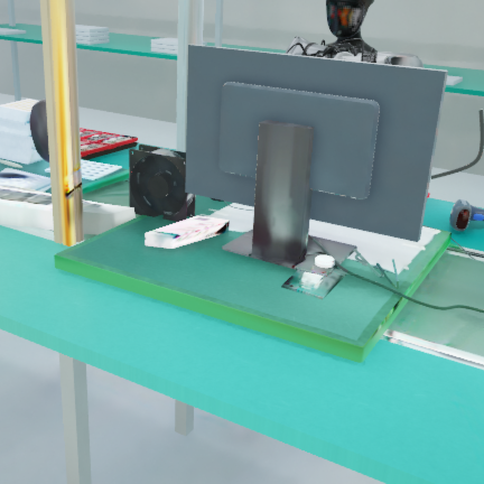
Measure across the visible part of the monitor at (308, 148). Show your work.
Physical size ≈ 37.5 cm
Edge pixels: (296, 269), (318, 57)
Size in the image = √((318 − 296)² + (269 − 57)²) = 213 px
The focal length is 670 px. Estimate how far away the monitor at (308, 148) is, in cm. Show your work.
Depth = focal length × physical size / size in the image = 670 × 37.5 / 213 = 118.0 cm
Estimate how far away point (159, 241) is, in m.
1.28
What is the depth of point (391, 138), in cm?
111.8
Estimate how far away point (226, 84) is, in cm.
121.8
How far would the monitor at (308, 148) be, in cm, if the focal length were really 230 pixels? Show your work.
Depth = focal length × physical size / size in the image = 230 × 37.5 / 213 = 40.5 cm
